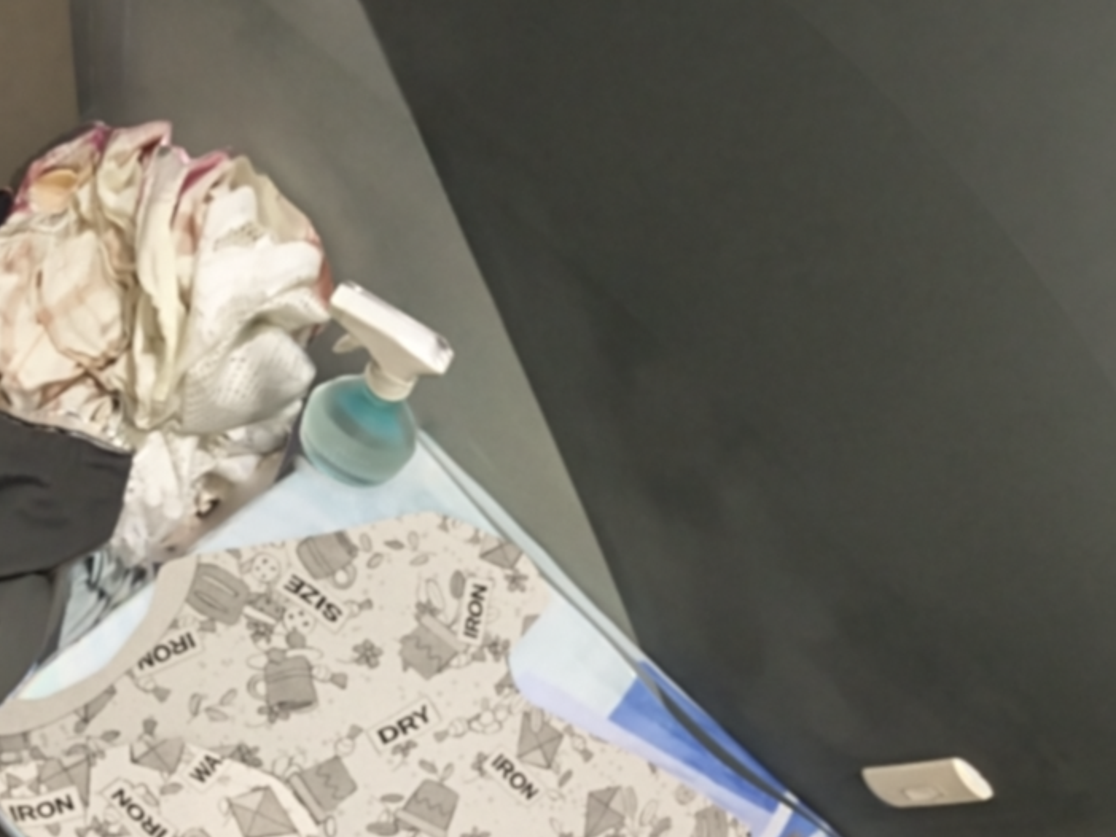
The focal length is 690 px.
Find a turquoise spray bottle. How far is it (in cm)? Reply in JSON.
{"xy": [368, 446], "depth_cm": 50.2}
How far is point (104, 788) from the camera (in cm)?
38.5
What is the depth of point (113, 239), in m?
0.600
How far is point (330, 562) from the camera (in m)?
0.539
